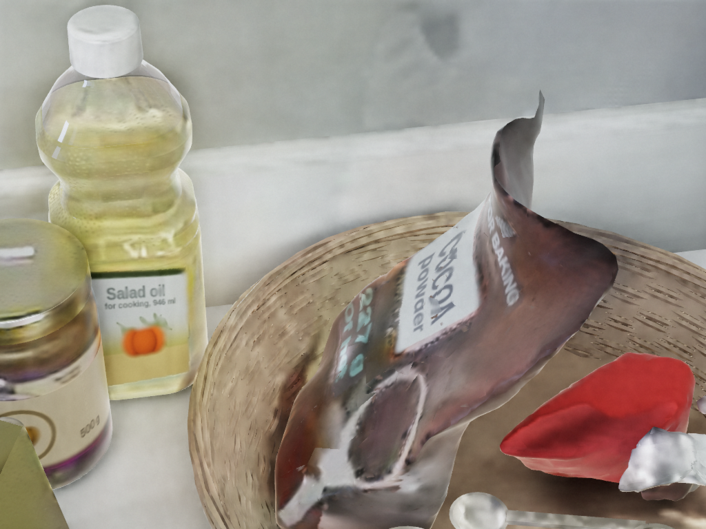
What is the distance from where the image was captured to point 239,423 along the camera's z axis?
29.23 inches

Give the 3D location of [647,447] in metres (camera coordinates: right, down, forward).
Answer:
(0.126, 0.078, 0.667)

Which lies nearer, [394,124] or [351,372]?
[351,372]

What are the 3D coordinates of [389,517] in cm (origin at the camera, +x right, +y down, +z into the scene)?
(1.6, 10.9, 67.0)

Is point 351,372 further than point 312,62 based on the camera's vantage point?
No

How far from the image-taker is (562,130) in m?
0.810

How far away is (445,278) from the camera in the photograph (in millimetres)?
694

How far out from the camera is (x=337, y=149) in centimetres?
79.3

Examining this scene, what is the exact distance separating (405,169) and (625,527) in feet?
0.752

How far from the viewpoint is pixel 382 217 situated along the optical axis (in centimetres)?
82.3

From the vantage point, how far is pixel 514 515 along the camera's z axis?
2.211 ft

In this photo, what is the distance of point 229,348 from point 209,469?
8.1 centimetres

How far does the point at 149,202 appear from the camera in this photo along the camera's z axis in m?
0.715

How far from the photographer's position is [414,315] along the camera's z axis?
2.274 ft

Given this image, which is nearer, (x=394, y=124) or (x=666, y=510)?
(x=666, y=510)

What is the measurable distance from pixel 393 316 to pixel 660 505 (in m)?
0.156

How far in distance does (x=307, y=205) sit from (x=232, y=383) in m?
0.111
